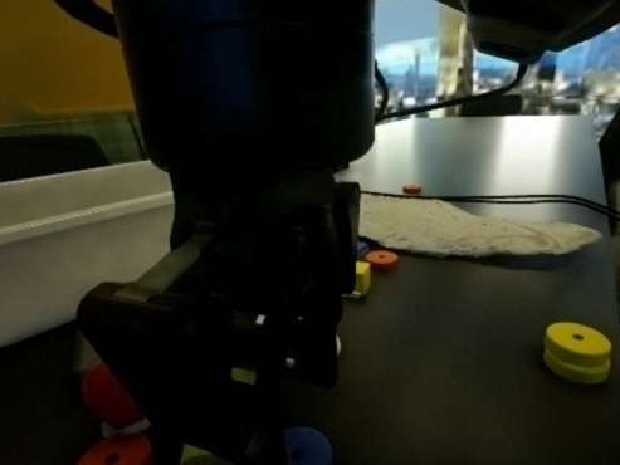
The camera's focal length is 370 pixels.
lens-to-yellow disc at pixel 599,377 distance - 22.0 centimetres
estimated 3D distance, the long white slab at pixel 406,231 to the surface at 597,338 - 24.4 centimetres
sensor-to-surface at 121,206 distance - 32.9 centimetres
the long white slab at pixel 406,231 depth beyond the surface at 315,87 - 36.2 centimetres
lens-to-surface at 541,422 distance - 20.0 centimetres
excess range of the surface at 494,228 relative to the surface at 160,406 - 32.4 centimetres
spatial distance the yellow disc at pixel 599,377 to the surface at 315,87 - 25.6 centimetres
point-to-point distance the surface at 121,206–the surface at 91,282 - 7.7 centimetres
